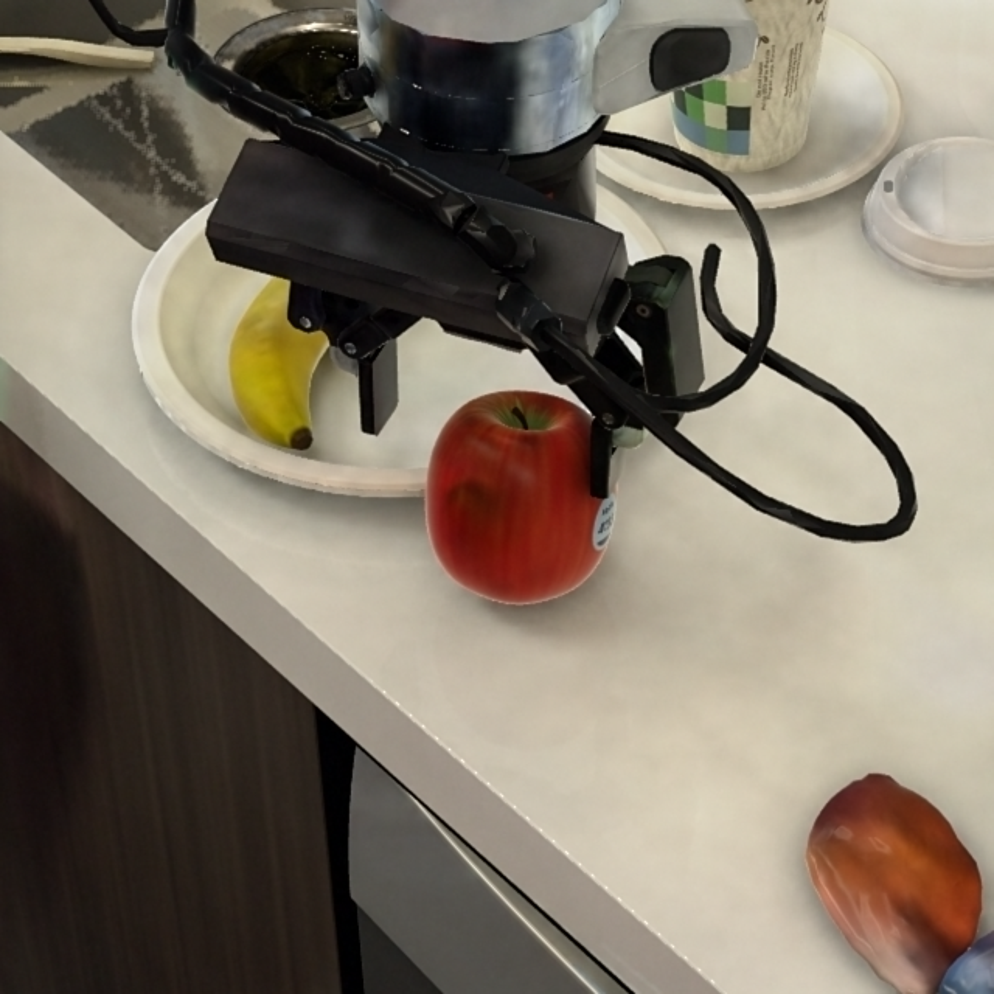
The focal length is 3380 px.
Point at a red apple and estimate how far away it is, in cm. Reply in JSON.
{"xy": [538, 527], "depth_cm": 123.3}
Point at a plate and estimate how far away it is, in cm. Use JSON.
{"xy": [295, 483], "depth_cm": 131.1}
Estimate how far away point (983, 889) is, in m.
1.170
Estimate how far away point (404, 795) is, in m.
1.281
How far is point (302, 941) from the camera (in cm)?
145.9
